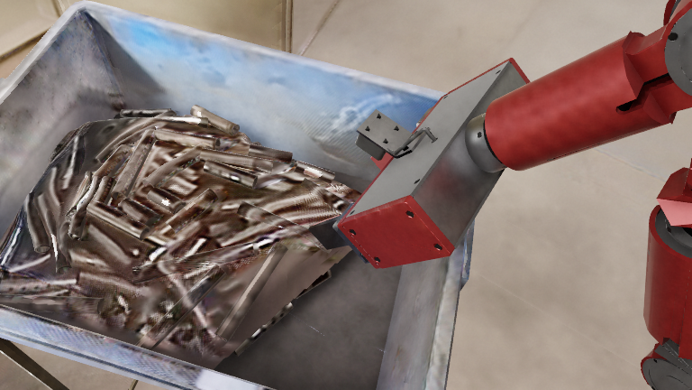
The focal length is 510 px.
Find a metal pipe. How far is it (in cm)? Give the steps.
Location: (237, 173)
Edges: (204, 164), (256, 182)
Size in pixels = √((256 - 204)² + (182 - 164)²) = 55 px
True size ≈ 5.7 cm
Depth = focal length · true size / size in pixels = 510 · 5.7 / 55 = 52.9 cm
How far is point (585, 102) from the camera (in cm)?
24.8
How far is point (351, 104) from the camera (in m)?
0.575
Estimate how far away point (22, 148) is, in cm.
52.6
